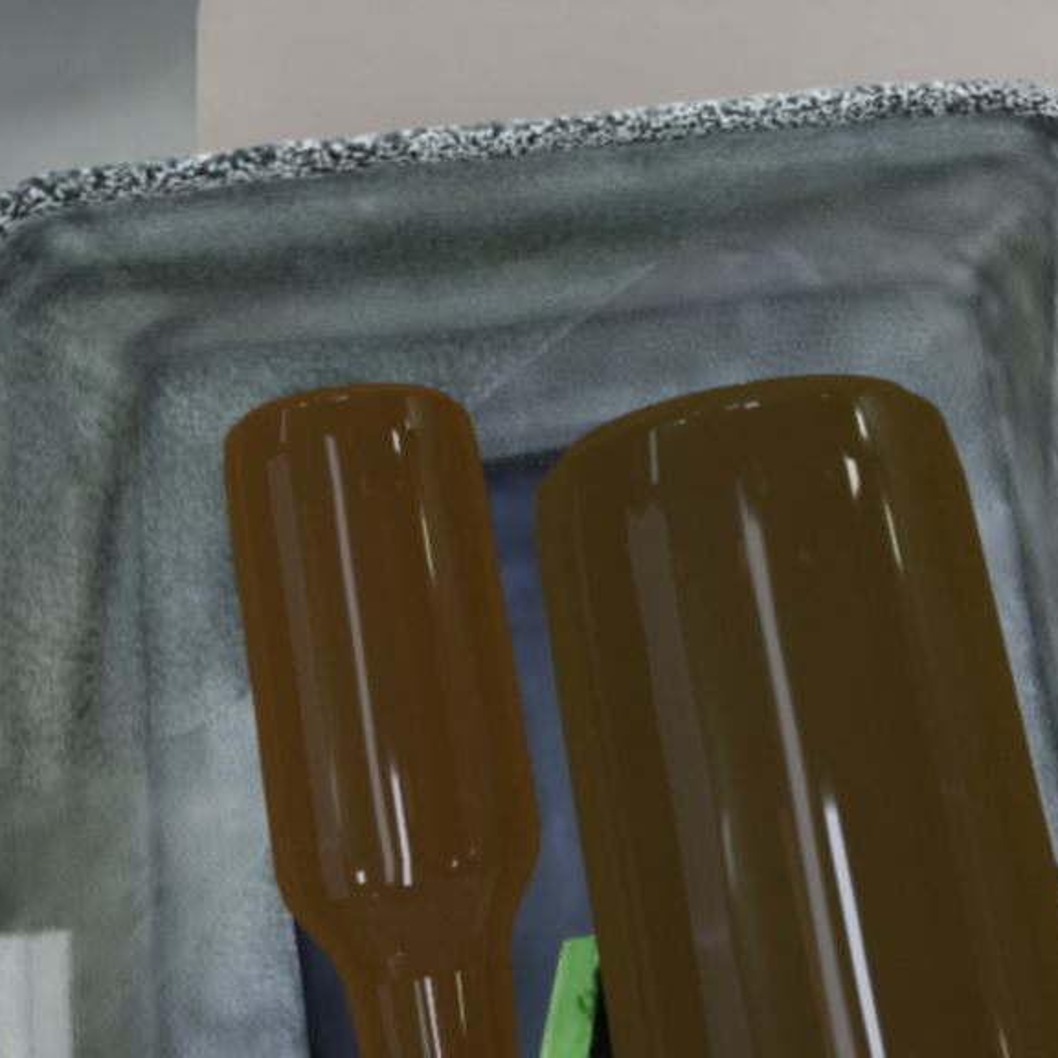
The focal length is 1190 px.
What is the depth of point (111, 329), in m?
0.252
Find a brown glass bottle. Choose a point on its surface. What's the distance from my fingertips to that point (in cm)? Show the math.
Where the fingertips would meet: at (838, 956), depth ≈ 15.3 cm
Brown glass bottle: at (739, 741), depth ≈ 11.8 cm
Ahead = object depth - fingertip depth = 11.8 - 15.3 = -3.5 cm
Right of the fingertips ≈ -1.4 cm
Down from the fingertips ≈ -3.4 cm
Straight-line distance = √(ahead² + right² + down²) = √((-3.5)² + (-1.4)² + (-3.4)²) = 5.1 cm
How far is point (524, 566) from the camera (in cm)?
28.6
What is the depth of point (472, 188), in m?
0.228
